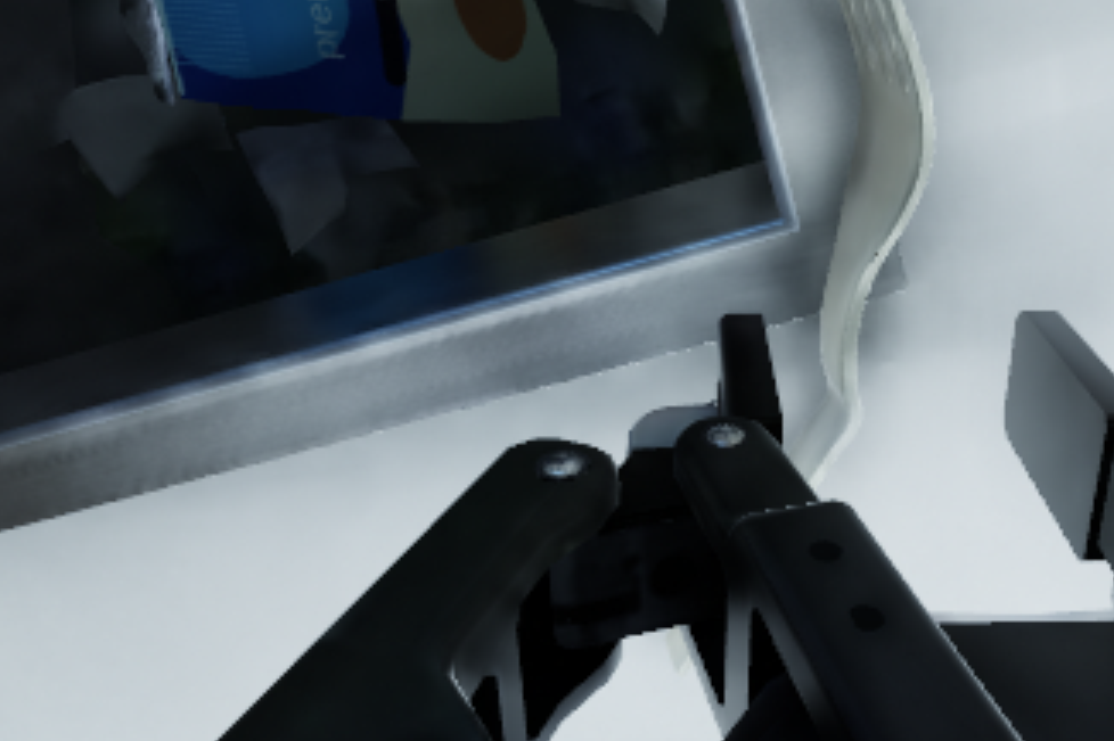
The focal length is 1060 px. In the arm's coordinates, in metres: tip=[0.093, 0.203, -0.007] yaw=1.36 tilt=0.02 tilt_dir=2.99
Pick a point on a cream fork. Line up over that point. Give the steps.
Cream fork: pixel (890, 83)
Where the gripper would land: (859, 314)
Gap right in the image ≈ 0.000 m
Gap up in the image ≈ 0.043 m
Image right, in the arm's axes = (cos(yaw), sin(yaw)) = (cos(1.36), sin(1.36)) = (0.209, 0.978)
Image up, in the arm's axes = (-sin(yaw), cos(yaw)) = (-0.978, 0.209)
Move = gap right × image right + gap up × image up = 0.000 × (0.209, 0.978) + 0.043 × (-0.978, 0.209) = (-0.042, 0.009) m
Goal = tip + move = (0.093, 0.203) + (-0.042, 0.009) = (0.051, 0.212) m
Distance to move = √((-0.042)² + 0.009²) = 0.043 m
Lined up to begin with (within 0.02 m)? 0.043 ≥ 0.02, so no
